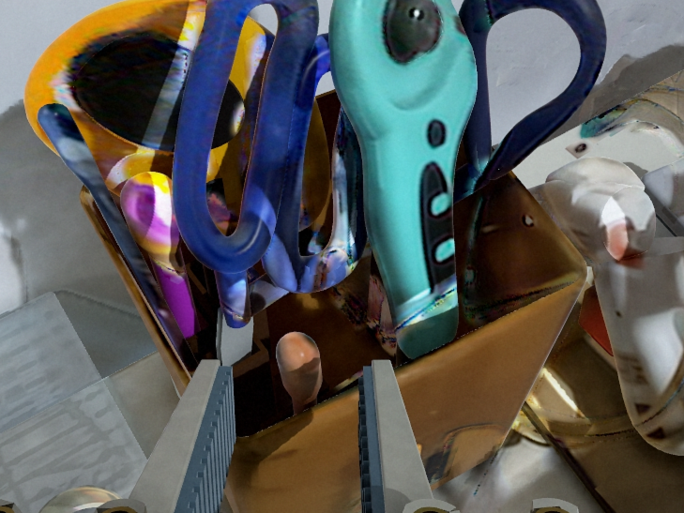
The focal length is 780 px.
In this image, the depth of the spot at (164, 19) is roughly 21 cm.
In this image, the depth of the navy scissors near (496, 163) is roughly 26 cm.
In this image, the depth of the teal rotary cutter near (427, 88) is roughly 24 cm.
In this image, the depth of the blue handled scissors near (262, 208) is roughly 24 cm.
